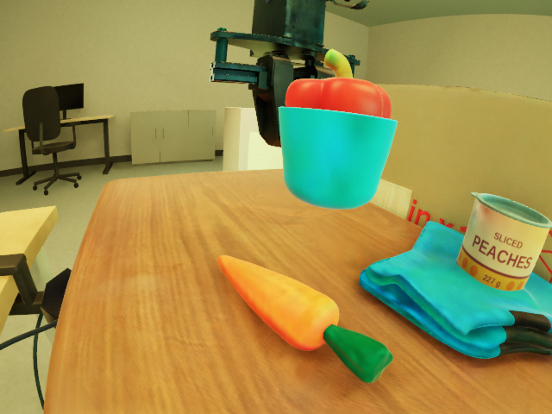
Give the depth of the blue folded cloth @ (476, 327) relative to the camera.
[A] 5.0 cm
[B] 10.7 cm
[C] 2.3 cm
[B]
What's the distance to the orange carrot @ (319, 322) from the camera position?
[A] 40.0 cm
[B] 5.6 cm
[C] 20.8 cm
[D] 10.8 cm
[D]
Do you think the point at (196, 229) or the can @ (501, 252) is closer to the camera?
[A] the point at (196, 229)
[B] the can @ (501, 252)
[B]
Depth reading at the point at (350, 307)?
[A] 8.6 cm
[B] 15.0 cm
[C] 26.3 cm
[B]
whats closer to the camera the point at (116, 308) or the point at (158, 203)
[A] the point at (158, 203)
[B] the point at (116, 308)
[B]
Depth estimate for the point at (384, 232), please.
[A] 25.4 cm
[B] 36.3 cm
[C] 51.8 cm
[A]
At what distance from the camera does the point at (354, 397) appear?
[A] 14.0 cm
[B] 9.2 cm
[B]
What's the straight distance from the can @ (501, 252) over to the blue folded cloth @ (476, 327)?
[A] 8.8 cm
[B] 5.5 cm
[B]
